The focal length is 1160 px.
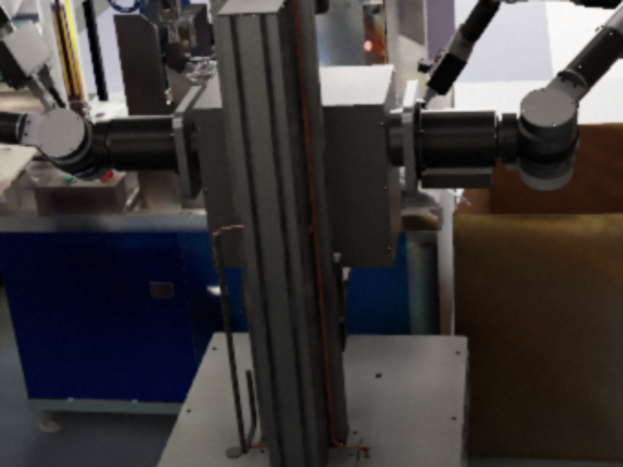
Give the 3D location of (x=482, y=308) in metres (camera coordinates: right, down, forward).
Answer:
(0.346, 0.151, 2.361)

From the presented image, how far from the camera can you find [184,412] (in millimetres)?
2082

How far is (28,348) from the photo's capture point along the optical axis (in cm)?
261.0

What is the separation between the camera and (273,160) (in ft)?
5.219

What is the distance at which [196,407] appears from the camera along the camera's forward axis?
6.873ft

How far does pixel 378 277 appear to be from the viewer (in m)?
2.394

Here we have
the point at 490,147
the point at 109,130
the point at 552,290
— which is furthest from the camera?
the point at 552,290

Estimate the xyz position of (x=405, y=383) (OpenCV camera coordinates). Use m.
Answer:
(0.170, 0.272, 2.113)

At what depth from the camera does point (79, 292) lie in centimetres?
251.9

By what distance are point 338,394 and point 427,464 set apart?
19.7 centimetres

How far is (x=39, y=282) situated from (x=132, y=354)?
260mm

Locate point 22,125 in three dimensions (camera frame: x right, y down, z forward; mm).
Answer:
(-476, -178, 1894)

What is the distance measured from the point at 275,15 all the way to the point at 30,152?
3.459 feet

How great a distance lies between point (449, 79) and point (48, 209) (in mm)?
881

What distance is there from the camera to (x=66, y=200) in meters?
2.418

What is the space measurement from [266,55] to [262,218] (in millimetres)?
237

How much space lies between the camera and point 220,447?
198.2 centimetres

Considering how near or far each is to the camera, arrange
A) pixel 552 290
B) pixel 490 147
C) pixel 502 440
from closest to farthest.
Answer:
pixel 490 147 → pixel 552 290 → pixel 502 440

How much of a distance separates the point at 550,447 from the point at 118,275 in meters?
0.990

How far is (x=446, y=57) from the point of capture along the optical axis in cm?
220.4

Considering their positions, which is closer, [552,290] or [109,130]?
[109,130]

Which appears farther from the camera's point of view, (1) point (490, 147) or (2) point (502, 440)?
(2) point (502, 440)
